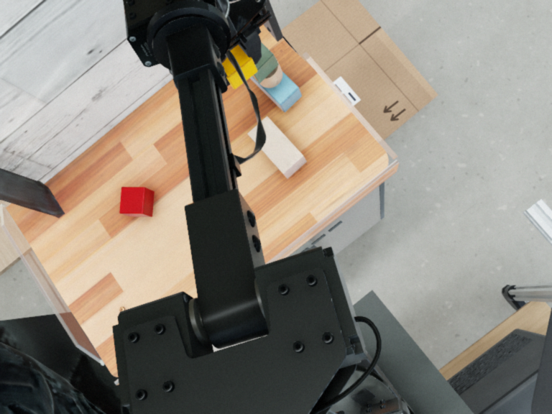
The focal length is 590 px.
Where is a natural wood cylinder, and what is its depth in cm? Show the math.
Pixel: (275, 74)
Opposite edges: (265, 87), (281, 71)
Apparent size = sqrt((281 - 265)**2 + (87 - 71)**2) = 23 px
True size ~ 2.6 cm
Distance from the camera = focal length * true size / apparent size = 590 * 2.6 / 23 = 66.7 cm
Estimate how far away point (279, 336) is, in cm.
23.4
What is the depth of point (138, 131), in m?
0.705
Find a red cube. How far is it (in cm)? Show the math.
Pixel: (130, 202)
Opposite edges: (120, 200), (153, 202)
Apparent size = sqrt((153 - 120)**2 + (202 - 200)**2) = 33 px
True size ~ 3.8 cm
Distance from the camera = focal length * true size / apparent size = 590 * 3.8 / 33 = 67.9 cm
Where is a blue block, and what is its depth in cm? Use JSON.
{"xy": [282, 93], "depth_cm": 64.9}
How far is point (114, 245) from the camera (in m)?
0.689
